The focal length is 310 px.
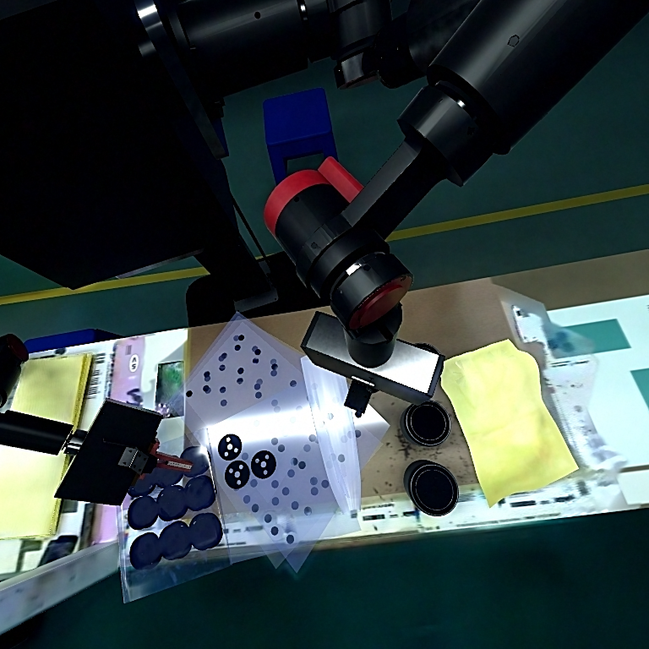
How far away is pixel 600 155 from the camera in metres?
1.57

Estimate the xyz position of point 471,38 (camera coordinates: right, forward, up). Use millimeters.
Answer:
(63, 135, 124)

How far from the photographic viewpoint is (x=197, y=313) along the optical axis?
3.968ft

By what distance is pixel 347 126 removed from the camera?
1.87 meters

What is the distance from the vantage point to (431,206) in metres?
1.60

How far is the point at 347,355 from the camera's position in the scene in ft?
1.04

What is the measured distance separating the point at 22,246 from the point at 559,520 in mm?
869

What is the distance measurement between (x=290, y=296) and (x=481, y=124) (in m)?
1.05

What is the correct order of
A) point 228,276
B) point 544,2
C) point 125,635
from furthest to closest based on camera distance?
point 228,276
point 125,635
point 544,2

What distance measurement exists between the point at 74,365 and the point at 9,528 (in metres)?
0.30

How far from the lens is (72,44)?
0.25 meters

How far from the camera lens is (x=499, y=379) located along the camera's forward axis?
0.56 metres

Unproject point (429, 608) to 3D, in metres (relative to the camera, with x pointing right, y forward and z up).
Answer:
(0.158, 0.469, -0.427)

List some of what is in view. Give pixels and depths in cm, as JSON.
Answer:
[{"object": "black round loudspeaker", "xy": [423, 429], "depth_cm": 47.2}, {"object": "blue block", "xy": [308, 111], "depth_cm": 130.5}, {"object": "translucent plastic roll", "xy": [344, 486], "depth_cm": 49.8}, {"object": "translucent plastic sheet", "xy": [256, 356], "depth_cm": 63.6}, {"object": "yellow sheet", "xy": [538, 456], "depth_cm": 51.1}, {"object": "black speaker", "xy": [428, 488], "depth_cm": 44.6}]

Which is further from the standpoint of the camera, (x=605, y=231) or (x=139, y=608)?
(x=605, y=231)

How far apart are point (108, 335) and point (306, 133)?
1.08m

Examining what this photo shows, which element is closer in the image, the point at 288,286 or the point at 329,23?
the point at 329,23

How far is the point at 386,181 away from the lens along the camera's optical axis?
0.541ft
